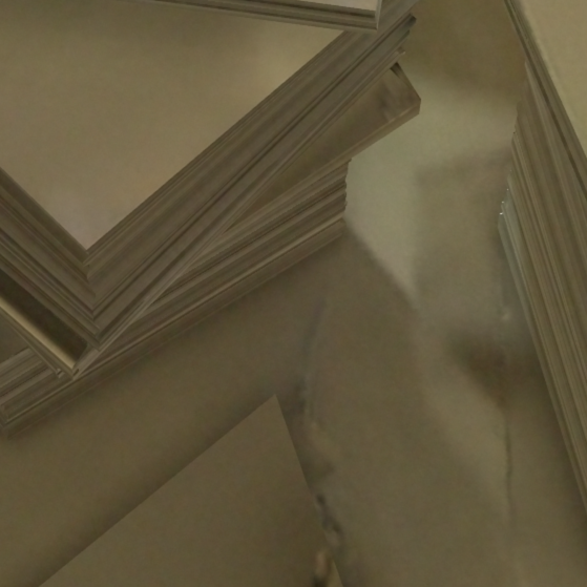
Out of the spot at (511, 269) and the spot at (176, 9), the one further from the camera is the spot at (511, 269).
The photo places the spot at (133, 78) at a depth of thirty-eight inches.
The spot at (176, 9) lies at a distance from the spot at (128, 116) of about two inches.
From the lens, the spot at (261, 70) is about thirty-eight inches away.
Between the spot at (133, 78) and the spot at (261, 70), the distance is two inches.
